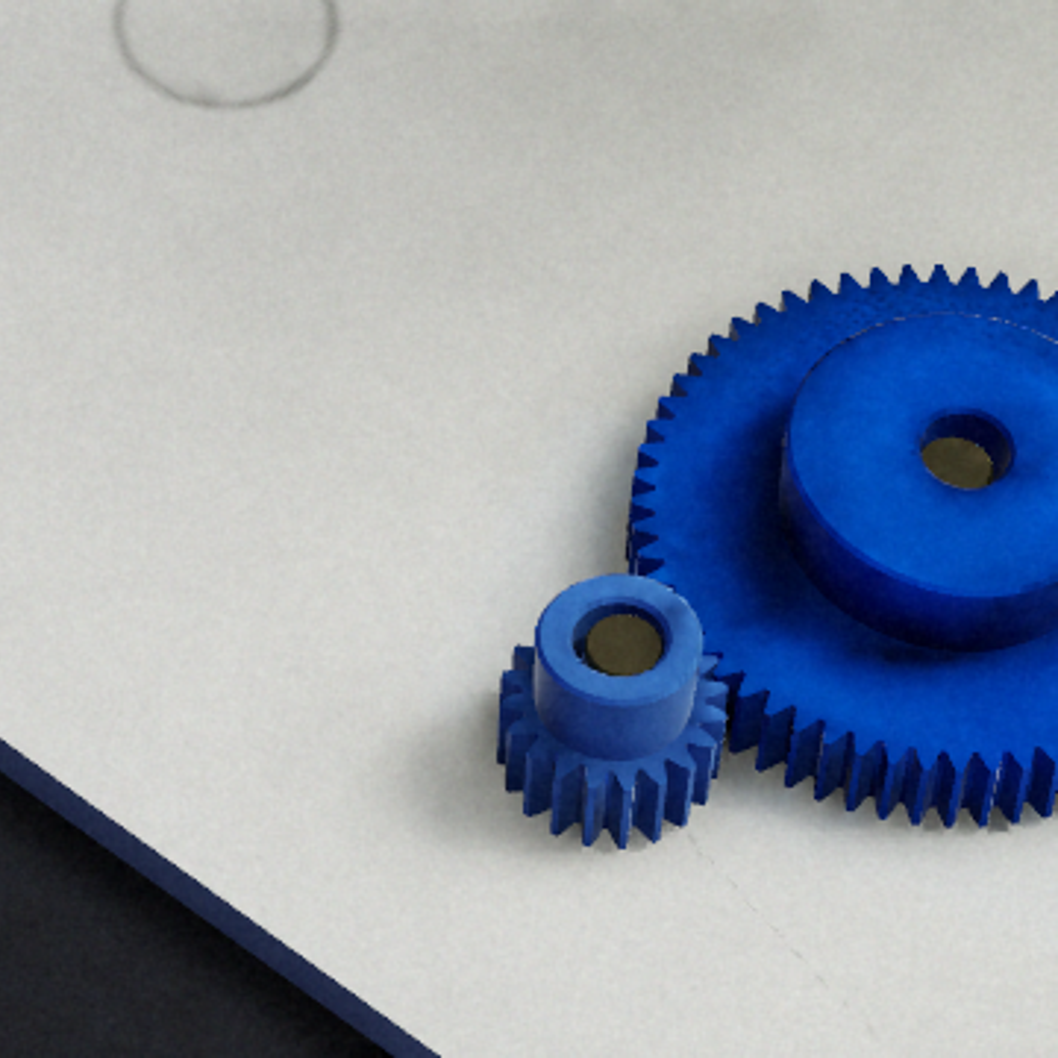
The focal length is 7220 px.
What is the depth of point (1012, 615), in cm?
69.3
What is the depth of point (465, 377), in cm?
73.0
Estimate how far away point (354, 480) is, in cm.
72.2
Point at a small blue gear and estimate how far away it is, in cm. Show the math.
Pixel: (671, 709)
Edge pixels: (603, 828), (622, 573)
Size in pixels = sqrt((622 - 603)^2 + (828 - 573)^2) = 256 px
True size: about 2.5 cm
Depth = focal length * true size / size in pixels = 7220 * 2.5 / 256 = 70.5 cm
